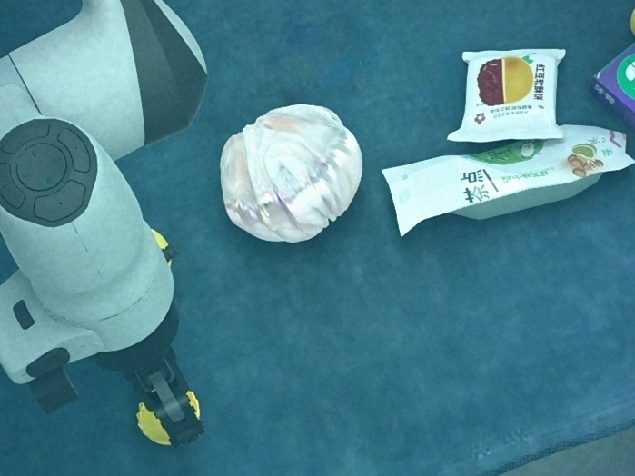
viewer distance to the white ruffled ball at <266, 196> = 1.83m
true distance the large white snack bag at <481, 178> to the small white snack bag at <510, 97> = 0.09m
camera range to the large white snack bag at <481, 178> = 1.83m
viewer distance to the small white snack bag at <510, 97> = 1.89m
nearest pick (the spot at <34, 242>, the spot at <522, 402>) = The spot at <34, 242>
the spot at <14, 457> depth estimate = 1.86m
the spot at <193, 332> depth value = 1.88m
